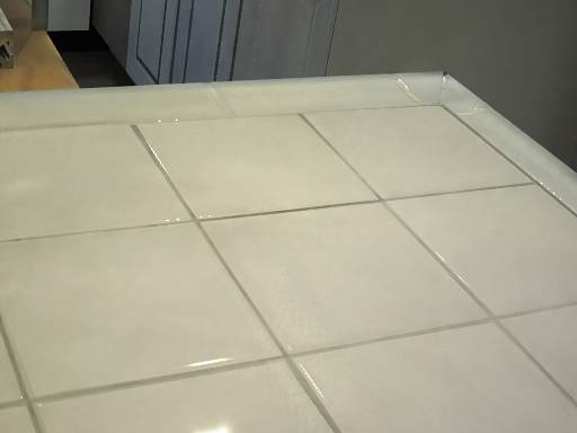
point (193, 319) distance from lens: 450 millimetres.
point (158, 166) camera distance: 564 millimetres.
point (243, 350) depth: 438 millimetres.
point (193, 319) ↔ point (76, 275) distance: 60 millimetres.
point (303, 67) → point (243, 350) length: 1336 millimetres.
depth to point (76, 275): 465 millimetres.
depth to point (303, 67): 1736 millimetres.
